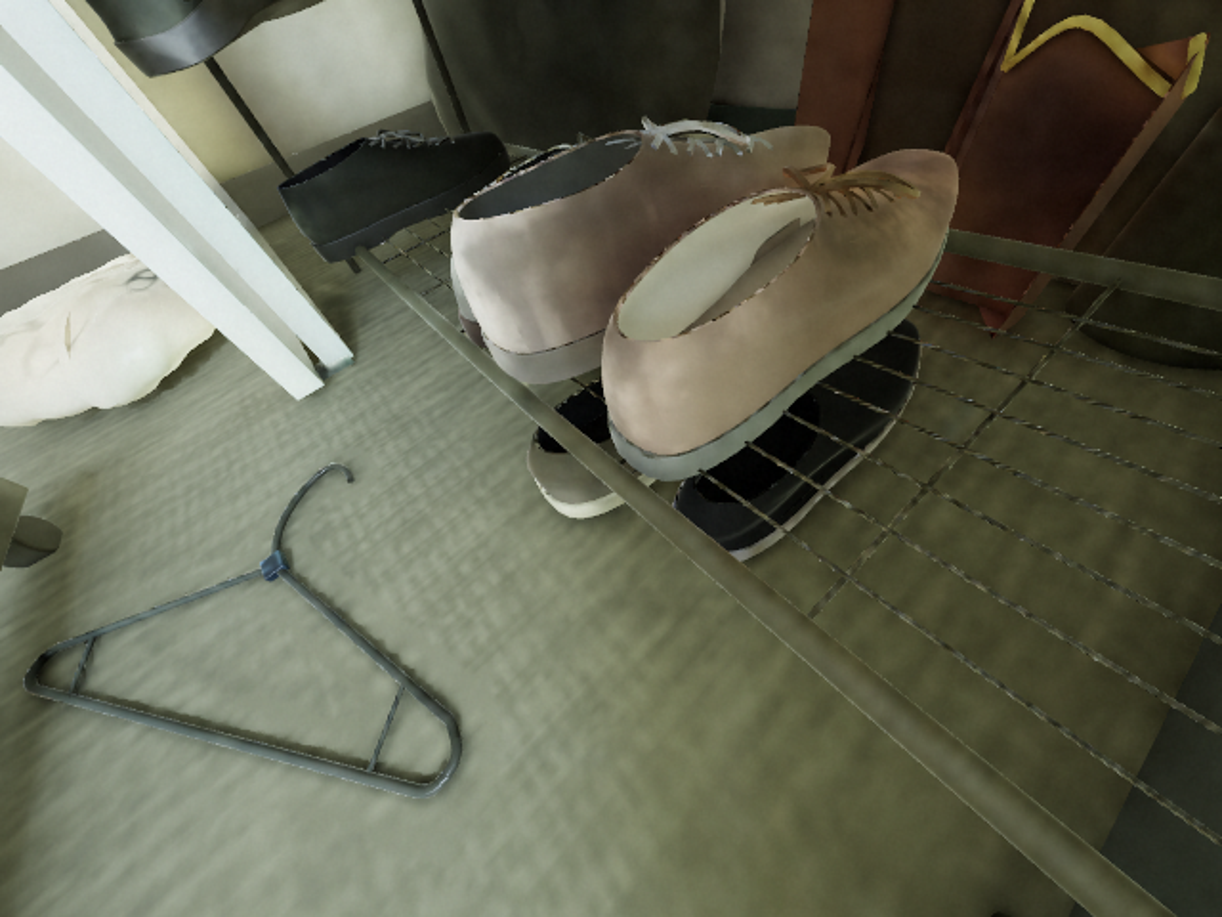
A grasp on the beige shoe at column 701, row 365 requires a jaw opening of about 10.1 cm.
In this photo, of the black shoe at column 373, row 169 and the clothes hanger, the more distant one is the black shoe.
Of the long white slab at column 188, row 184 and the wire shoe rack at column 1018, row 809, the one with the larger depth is the long white slab.
